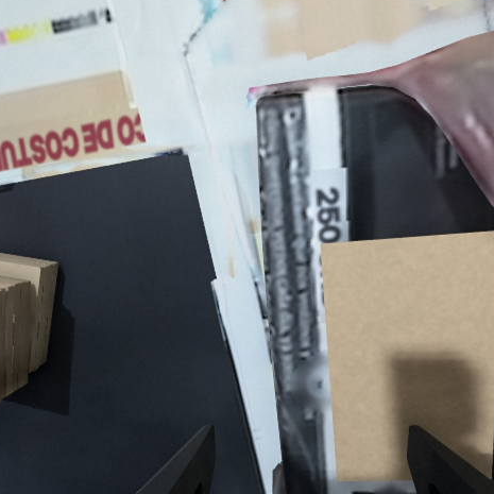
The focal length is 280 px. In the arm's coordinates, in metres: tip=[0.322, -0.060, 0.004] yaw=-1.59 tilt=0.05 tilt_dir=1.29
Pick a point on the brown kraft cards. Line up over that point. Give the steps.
Brown kraft cards: pixel (431, 320)
Going straight down, the gripper lands at: (309, 394)
Offset right in the image: about 0.044 m
Offset up in the image: about 0.037 m
Image right, in the arm's axes = (cos(yaw), sin(yaw)) = (cos(-1.59), sin(-1.59)) = (-0.019, -1.000)
Image up, in the arm's axes = (-sin(yaw), cos(yaw)) = (1.000, -0.019)
Move = offset right * image right + offset up * image up = 0.044 * (-0.019, -1.000) + 0.037 * (1.000, -0.019) = (0.036, -0.045) m
New position = tip + move = (0.322, -0.060) + (0.036, -0.045) = (0.358, -0.105) m
Distance to move = sqrt(0.036^2 + (-0.045)^2) = 0.058 m
Lined up already (within 0.02 m)? 0.058 >= 0.02, so no
